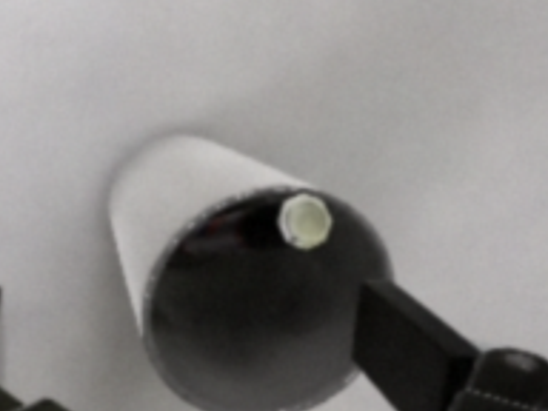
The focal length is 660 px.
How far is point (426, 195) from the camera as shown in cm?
39.0

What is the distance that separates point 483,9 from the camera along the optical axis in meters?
0.370

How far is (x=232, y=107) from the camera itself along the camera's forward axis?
335 mm

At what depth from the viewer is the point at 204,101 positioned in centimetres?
32.9

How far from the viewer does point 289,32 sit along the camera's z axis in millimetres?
336
